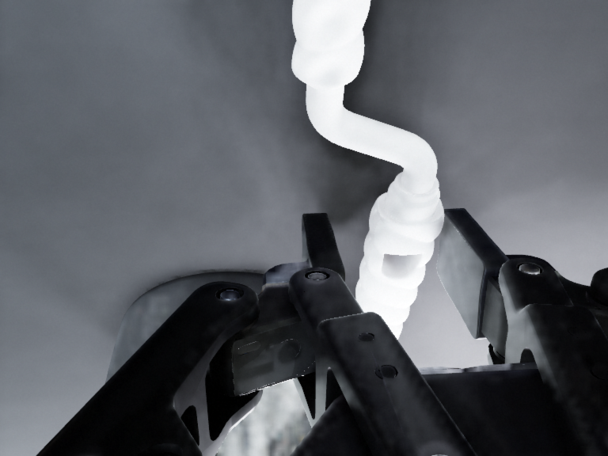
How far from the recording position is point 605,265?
0.212 meters

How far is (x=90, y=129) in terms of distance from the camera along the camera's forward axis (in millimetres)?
156

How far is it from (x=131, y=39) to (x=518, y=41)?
0.305ft

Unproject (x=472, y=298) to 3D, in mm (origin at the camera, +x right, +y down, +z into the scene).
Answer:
(42, 18, 145)

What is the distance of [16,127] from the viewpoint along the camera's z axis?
15.4 centimetres

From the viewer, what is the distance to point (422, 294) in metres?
0.222

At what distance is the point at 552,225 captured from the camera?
0.634ft

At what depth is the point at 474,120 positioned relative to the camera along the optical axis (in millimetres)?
158

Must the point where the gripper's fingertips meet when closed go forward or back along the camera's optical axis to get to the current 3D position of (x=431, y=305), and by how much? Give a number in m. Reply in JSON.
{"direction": "forward", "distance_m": 0.055}

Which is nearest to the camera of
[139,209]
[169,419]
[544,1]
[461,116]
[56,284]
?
[169,419]

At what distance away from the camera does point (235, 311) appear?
0.113 metres

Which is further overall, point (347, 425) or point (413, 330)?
point (413, 330)

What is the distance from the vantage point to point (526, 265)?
0.129 metres

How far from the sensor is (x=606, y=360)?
0.302ft

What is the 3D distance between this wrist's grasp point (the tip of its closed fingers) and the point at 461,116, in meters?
0.042

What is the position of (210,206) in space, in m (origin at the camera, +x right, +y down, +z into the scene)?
(-0.029, -0.007, 0.180)

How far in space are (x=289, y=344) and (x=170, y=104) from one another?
71mm

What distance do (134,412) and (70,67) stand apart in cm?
9.2

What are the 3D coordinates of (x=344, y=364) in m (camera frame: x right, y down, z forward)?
(0.006, 0.022, 0.091)

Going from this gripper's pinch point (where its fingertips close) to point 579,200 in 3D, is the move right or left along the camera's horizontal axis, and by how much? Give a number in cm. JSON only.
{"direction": "right", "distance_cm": 6.5}

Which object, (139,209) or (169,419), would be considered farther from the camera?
(139,209)

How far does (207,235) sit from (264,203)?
2.4 centimetres

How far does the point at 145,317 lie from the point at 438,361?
13.7 cm

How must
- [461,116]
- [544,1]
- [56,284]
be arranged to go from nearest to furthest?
1. [544,1]
2. [461,116]
3. [56,284]

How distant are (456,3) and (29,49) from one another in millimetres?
101

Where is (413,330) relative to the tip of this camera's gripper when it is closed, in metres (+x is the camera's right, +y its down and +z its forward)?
(0.023, 0.040, 0.069)

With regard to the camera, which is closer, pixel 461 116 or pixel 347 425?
pixel 347 425
